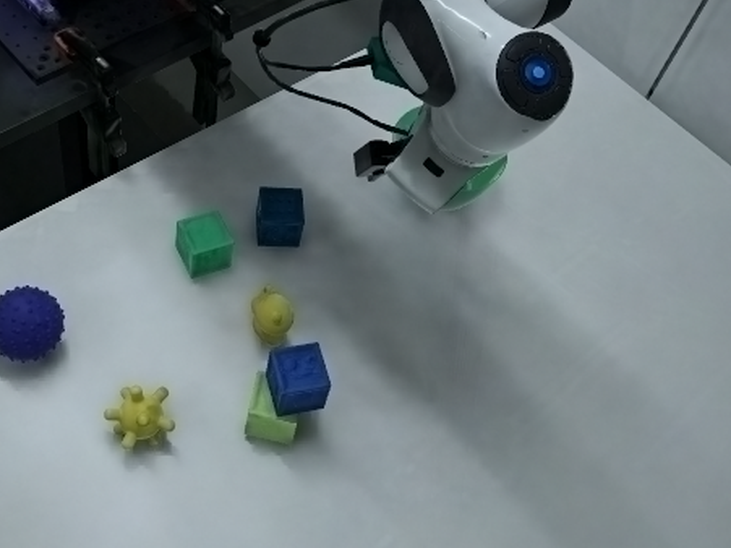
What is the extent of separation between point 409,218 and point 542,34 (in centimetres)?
52.1

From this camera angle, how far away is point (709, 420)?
3.897 ft

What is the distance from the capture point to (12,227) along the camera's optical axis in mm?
1153

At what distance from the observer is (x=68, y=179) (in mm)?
1587

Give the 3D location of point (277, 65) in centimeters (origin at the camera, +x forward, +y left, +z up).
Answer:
(89.5, 8.3, 19.7)

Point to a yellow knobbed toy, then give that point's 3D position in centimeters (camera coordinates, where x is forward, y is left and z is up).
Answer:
(136, 423), at (99.2, 24.0, -15.8)

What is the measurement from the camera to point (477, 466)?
3.592ft

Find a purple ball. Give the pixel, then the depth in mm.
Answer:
[34, 321], 1002 mm

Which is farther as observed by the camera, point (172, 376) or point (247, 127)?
point (247, 127)

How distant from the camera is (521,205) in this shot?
4.355 feet

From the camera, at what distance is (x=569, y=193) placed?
1.35 meters

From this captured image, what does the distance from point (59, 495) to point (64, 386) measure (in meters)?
0.13

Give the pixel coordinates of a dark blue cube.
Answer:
(271,229)

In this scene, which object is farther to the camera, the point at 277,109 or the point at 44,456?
the point at 277,109

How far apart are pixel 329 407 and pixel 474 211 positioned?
36.4 cm

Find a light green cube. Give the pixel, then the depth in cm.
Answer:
[261, 401], 102.8 cm

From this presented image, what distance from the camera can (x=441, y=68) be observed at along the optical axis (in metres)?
0.80

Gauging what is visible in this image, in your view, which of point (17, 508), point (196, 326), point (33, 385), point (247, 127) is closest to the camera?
point (17, 508)

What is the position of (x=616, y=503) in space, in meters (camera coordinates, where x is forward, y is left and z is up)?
(1.103, -0.275, -0.253)

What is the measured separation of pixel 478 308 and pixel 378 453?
243mm

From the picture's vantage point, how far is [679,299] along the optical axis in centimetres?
128.5
